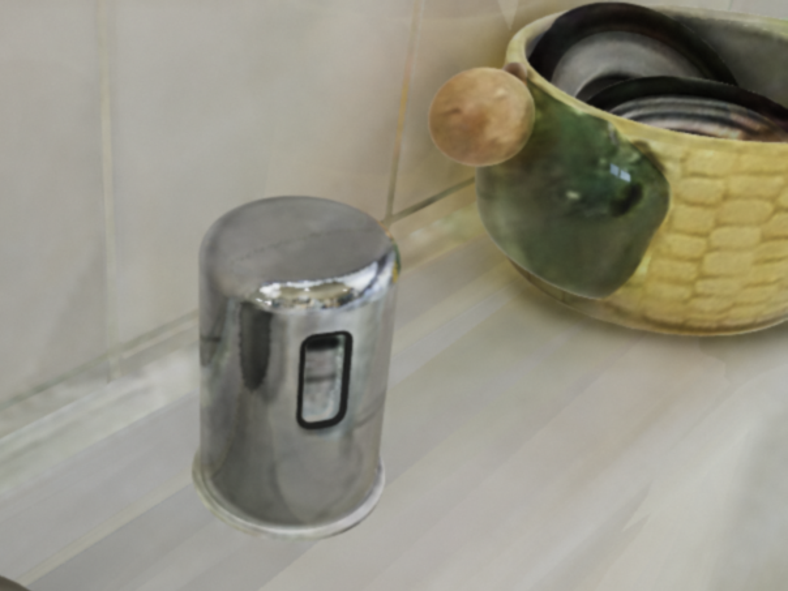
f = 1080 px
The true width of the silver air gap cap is 4 centimeters.
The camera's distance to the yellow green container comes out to 28 centimeters.
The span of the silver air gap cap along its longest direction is 8 centimeters.
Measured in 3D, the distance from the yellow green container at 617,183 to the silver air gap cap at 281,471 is 12 centimeters.
